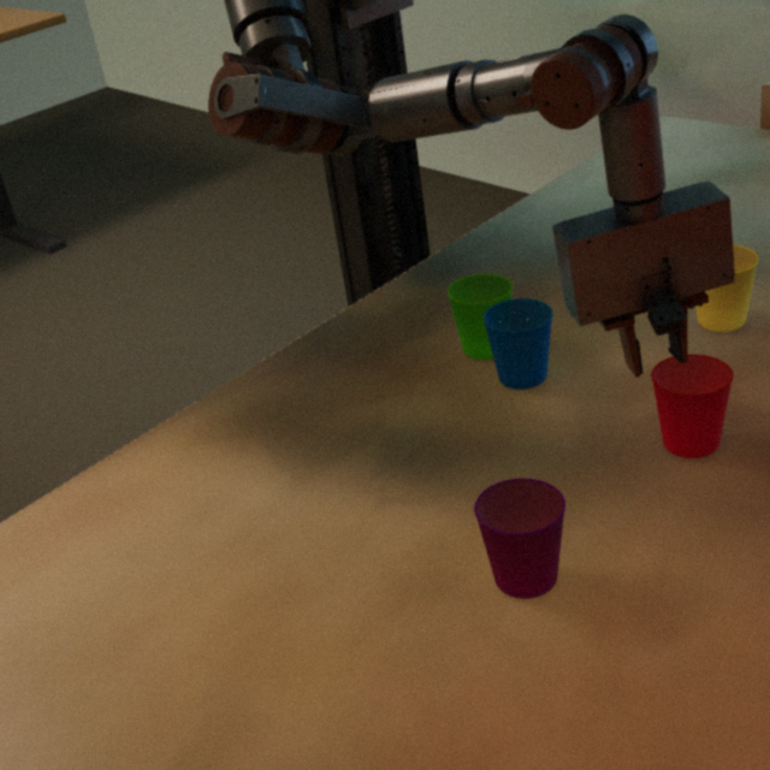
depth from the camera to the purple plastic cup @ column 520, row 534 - 88.2 cm.
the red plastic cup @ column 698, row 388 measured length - 10.0 cm.
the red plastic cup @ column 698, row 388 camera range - 108.9 cm.
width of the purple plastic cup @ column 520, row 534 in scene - 6.5 cm.
